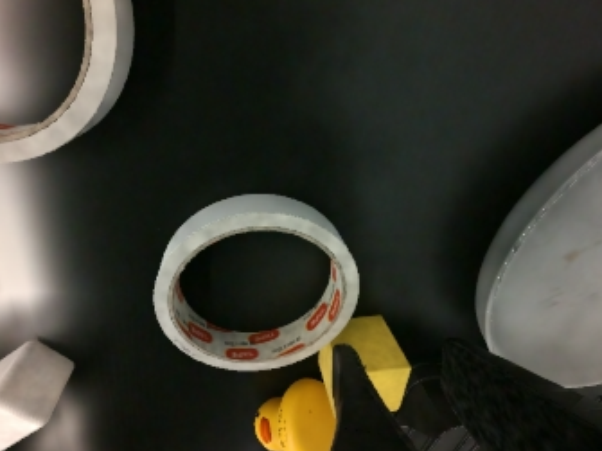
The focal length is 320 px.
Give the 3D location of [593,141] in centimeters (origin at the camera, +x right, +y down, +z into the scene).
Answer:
(11.4, -3.4, 13.8)

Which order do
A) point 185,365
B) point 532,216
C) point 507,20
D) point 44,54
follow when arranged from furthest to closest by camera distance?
point 185,365, point 532,216, point 507,20, point 44,54

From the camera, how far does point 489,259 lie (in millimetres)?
163

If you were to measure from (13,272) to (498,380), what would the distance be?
18.8 centimetres

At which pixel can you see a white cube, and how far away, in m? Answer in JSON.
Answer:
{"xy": [31, 401], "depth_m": 0.131}

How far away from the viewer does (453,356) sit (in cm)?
11.4

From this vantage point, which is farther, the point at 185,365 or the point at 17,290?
the point at 185,365

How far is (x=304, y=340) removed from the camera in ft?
0.54

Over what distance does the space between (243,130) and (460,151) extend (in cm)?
9.5

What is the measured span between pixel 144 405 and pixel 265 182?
0.538ft

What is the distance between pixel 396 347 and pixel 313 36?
5.77 inches

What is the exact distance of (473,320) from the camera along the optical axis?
20.7 cm

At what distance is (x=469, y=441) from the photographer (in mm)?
258

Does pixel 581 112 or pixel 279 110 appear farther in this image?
pixel 581 112

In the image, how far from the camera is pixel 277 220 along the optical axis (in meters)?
0.12

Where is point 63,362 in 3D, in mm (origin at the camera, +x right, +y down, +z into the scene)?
(-125, 71, 153)

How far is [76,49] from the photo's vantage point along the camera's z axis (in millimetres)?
96

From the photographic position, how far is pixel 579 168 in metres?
0.14
